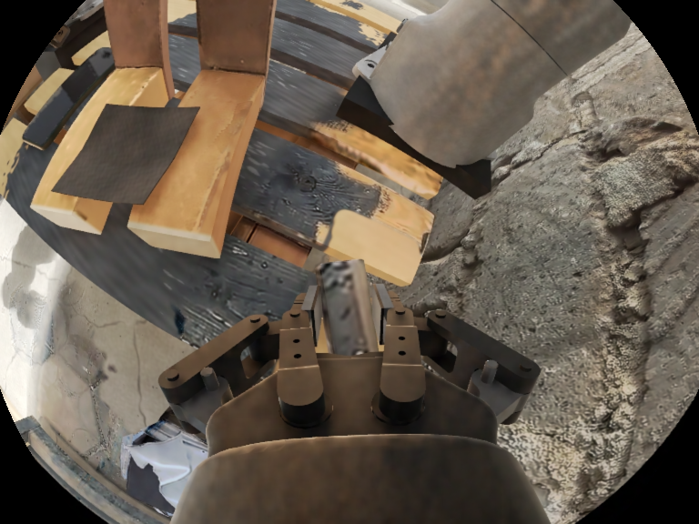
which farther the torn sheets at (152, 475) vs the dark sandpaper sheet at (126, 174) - the torn sheets
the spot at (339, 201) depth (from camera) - 21.0 cm
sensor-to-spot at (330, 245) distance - 20.0 cm
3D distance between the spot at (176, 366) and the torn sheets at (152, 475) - 40.5 cm
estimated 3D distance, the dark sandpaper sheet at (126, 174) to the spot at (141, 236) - 4.3 cm
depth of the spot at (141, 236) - 12.8 cm
